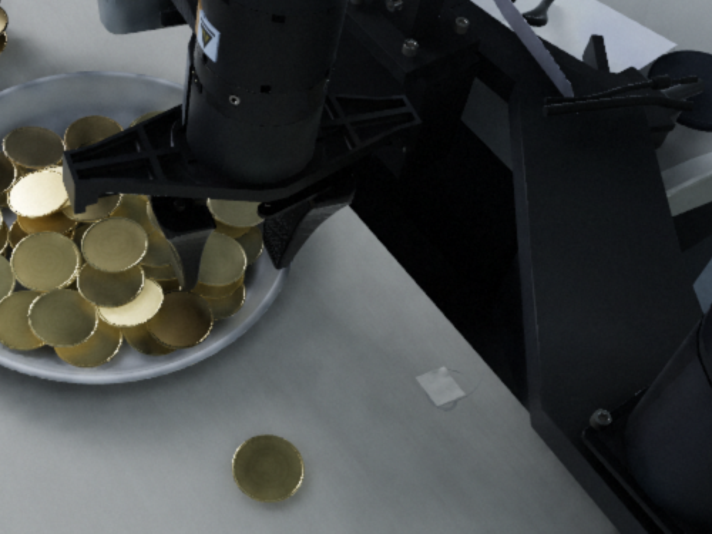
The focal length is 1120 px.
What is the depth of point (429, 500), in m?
0.518
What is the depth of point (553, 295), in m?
0.572
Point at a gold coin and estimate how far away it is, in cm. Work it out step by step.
Pixel: (53, 261)
Opposite edges: (11, 269), (77, 253)
Size in the image = sqrt((77 - 11)^2 + (269 - 253)^2) = 68 px
True size ≈ 3.3 cm
Depth = focal length * true size / size in the image = 1120 * 3.3 / 68 = 54.4 cm
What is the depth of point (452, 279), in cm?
91.7
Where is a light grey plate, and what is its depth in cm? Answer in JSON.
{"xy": [27, 104], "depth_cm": 62.2}
